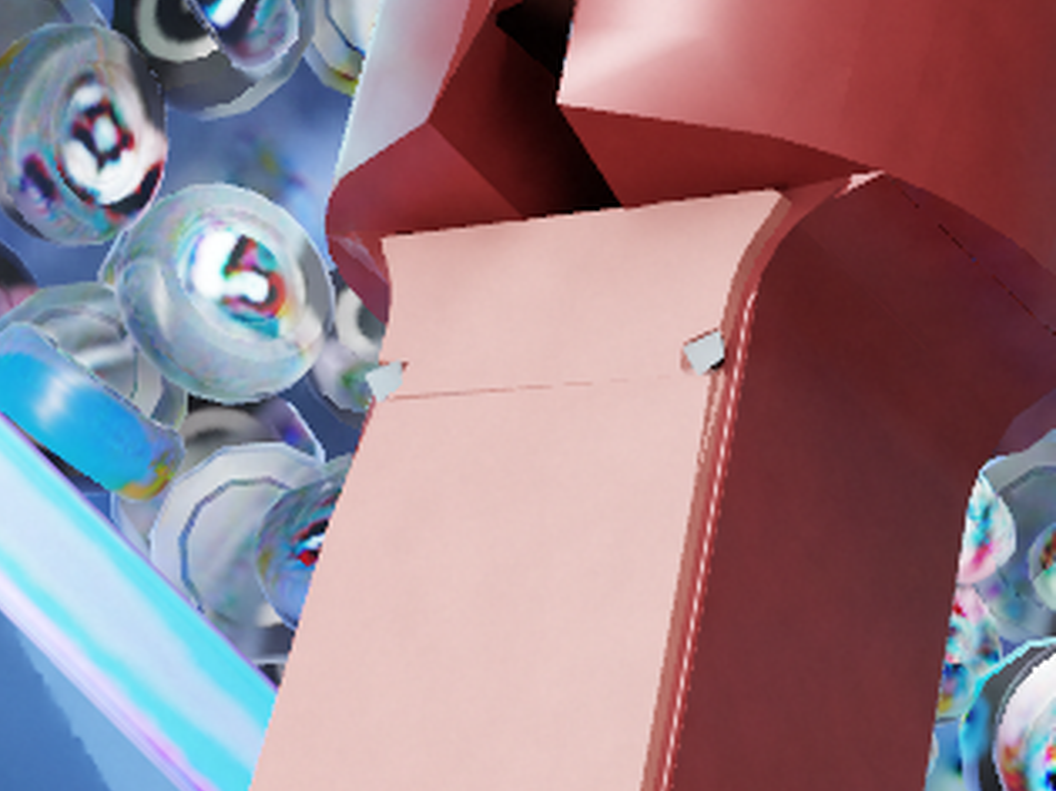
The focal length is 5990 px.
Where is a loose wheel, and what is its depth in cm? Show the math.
Location: (189, 279)
Edges: (146, 214), (304, 373)
Apparent size = √((304 - 146)² + (373 - 214)²) = 224 px
Actual size ≈ 3.4 cm
Depth = focal length · actual size / apparent size = 5990 · 3.4 / 224 = 90.9 cm
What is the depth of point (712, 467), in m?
0.427
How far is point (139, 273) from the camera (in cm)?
91.3
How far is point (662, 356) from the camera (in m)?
0.432
